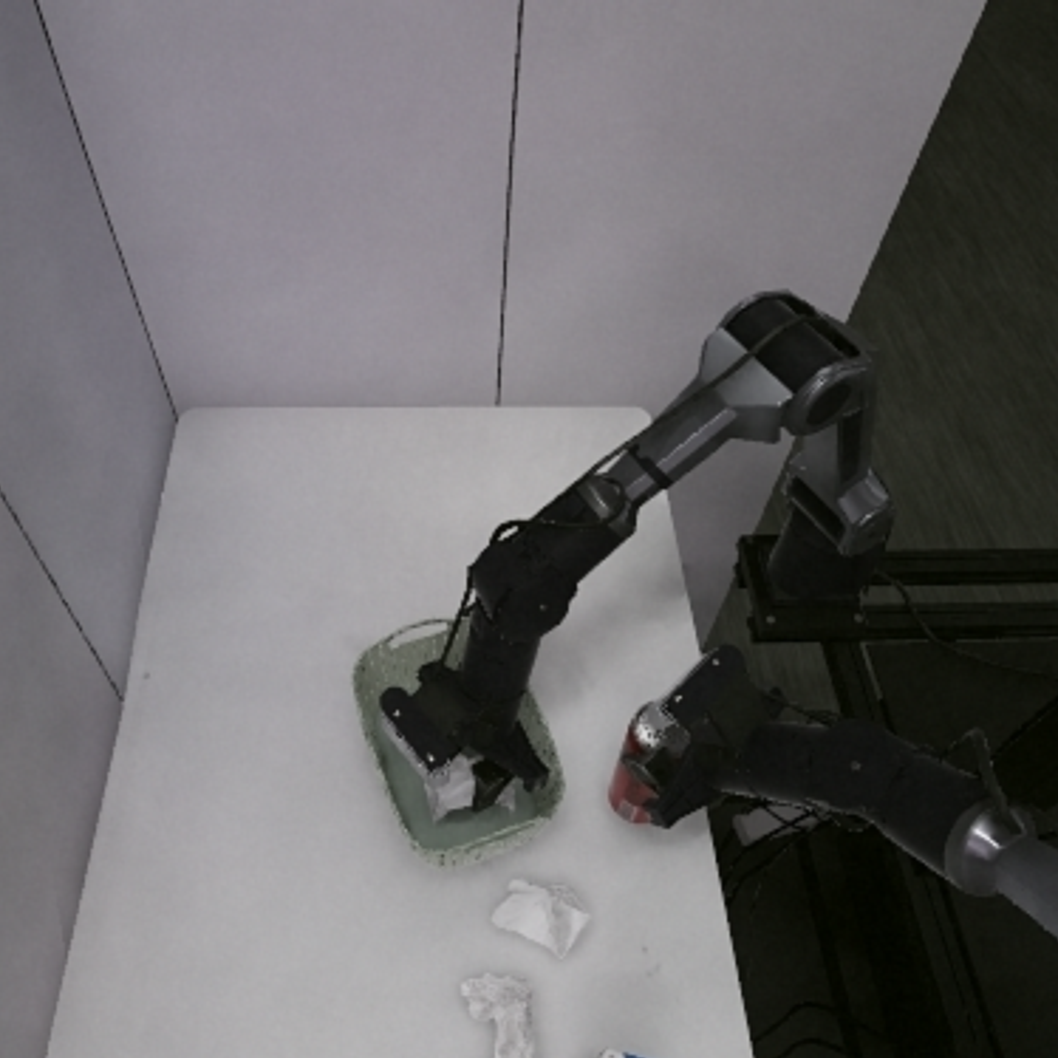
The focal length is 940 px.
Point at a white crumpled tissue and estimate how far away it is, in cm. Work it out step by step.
Pixel: (544, 906)
Edges: (512, 896), (580, 930)
Size in pixels = sqrt((580 - 512)^2 + (930 - 896)^2) = 76 px
Actual size: about 6.5 cm
Depth = focal length * actual size / size in pixels = 940 * 6.5 / 76 = 80.4 cm
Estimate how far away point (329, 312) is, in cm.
106.1
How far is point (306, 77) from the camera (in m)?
0.844
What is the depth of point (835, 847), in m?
1.383
